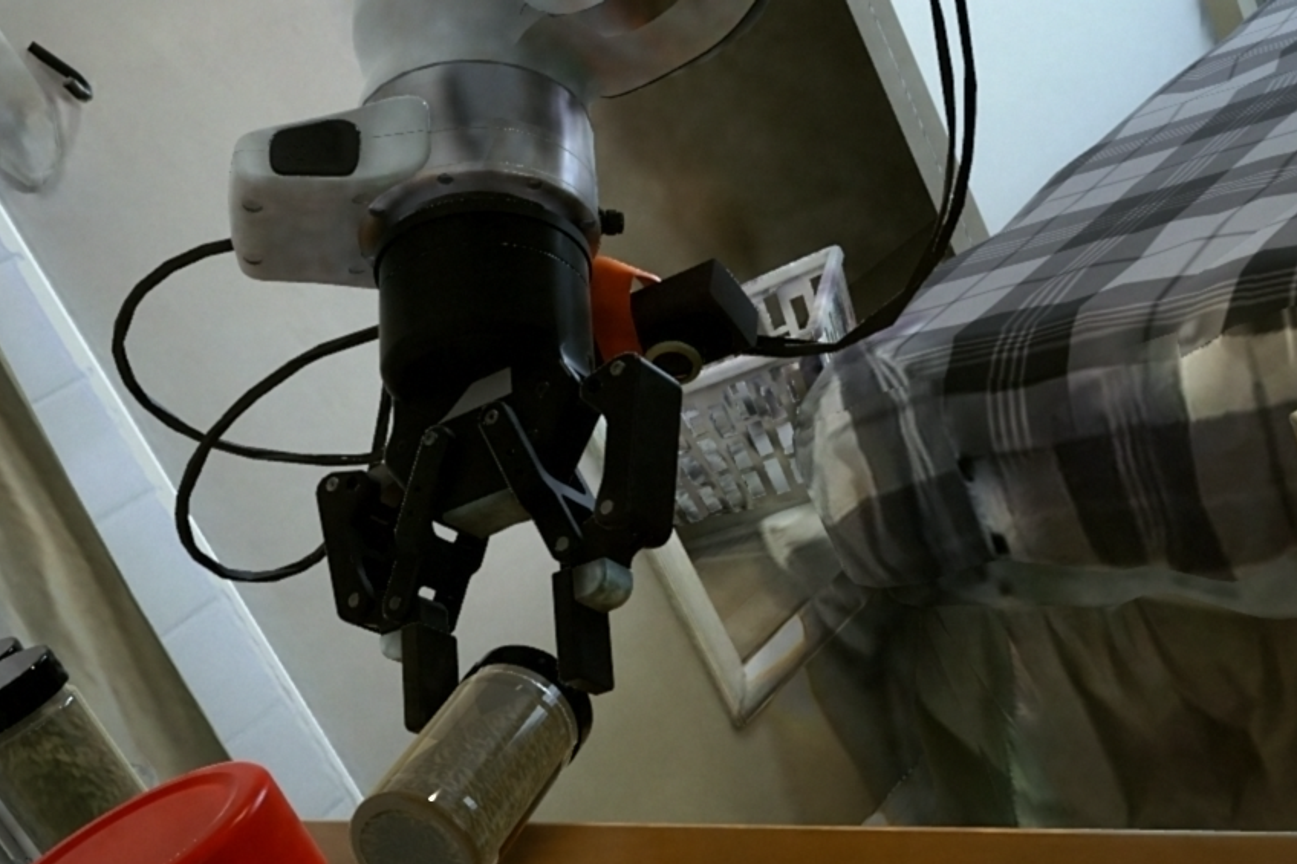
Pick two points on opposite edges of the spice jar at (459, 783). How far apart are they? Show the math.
Physical size ≈ 4.2 cm
Endpoints: (407, 747), (523, 827)
Apparent size = √((523 − 407)² + (827 − 747)²) = 141 px
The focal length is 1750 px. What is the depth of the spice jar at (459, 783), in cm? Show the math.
Depth = focal length × physical size / apparent size = 1750 × 4.2 / 141 = 52.1 cm
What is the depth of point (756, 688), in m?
2.04
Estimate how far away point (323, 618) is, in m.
1.67
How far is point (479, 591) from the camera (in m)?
1.80
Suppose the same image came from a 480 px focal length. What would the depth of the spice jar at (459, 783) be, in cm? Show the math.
Depth = focal length × physical size / apparent size = 480 × 4.2 / 141 = 14.3 cm
